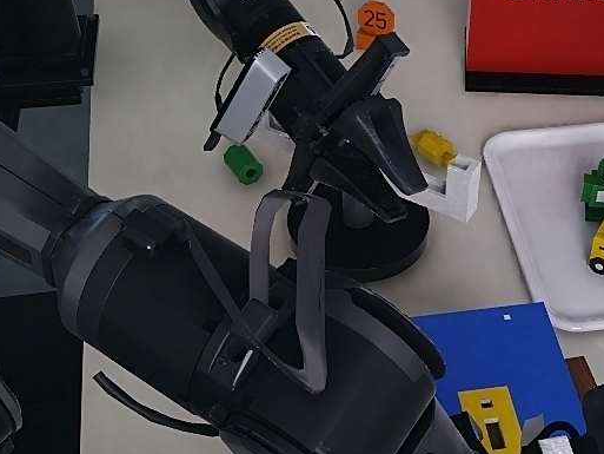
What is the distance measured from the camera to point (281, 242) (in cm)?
101.8

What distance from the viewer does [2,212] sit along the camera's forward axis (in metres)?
0.395

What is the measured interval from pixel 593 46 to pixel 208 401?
887mm

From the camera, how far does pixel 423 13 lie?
1277mm

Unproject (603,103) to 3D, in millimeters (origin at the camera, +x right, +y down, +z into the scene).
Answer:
(315, -129, 1146)

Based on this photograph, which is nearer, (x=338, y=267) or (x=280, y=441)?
(x=280, y=441)

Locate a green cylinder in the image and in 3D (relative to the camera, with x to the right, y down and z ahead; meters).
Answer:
(245, 163), at (-0.054, -0.061, 1.059)

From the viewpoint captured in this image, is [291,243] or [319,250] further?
[291,243]

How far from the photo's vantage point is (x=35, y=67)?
1184 millimetres

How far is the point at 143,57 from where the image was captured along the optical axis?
123.4 cm

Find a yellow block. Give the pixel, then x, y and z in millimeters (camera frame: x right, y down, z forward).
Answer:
[437, 143], at (132, -81, 1071)

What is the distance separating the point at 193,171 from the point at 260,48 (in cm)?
34.4

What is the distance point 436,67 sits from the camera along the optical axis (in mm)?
1201

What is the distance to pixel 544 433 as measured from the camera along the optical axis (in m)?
0.457

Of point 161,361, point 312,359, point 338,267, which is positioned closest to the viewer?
point 312,359

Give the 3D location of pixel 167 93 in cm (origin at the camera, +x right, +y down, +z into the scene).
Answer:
(-14.3, -14.2, 118.5)

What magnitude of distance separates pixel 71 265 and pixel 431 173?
736mm

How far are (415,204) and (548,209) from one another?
0.127 m

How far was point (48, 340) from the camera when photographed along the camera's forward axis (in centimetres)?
192.6
